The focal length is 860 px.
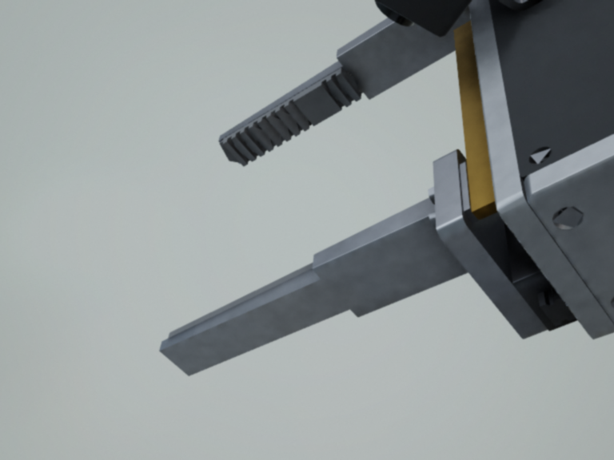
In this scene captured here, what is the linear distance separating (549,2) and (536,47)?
1.7cm

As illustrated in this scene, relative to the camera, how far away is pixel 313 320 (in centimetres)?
22.2

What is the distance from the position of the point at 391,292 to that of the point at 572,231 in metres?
0.058

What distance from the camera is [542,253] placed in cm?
16.7

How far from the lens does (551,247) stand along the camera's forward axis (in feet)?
0.545

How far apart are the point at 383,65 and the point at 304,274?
0.331 ft

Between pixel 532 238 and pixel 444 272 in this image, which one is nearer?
pixel 532 238

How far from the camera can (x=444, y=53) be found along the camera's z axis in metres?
0.284

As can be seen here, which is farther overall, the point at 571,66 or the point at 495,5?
the point at 495,5

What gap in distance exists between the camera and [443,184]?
18.3 cm

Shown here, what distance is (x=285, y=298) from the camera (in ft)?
0.713

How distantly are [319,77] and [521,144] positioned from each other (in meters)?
0.136

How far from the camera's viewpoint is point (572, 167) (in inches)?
6.16

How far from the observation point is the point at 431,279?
20.7cm

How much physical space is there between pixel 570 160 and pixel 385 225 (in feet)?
0.179

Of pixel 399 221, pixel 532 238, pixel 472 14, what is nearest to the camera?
pixel 532 238

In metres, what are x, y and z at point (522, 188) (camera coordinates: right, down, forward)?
(0.040, -0.008, 0.162)

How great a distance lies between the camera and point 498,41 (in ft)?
0.670

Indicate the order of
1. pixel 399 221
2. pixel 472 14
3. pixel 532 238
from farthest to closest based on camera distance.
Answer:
pixel 472 14 → pixel 399 221 → pixel 532 238

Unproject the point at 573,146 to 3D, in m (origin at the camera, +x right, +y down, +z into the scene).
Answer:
(0.049, -0.015, 0.160)

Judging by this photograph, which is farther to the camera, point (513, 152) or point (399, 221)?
point (399, 221)

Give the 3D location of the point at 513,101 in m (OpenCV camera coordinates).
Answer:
(0.044, -0.027, 0.183)

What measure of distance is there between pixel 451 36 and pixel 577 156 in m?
0.132
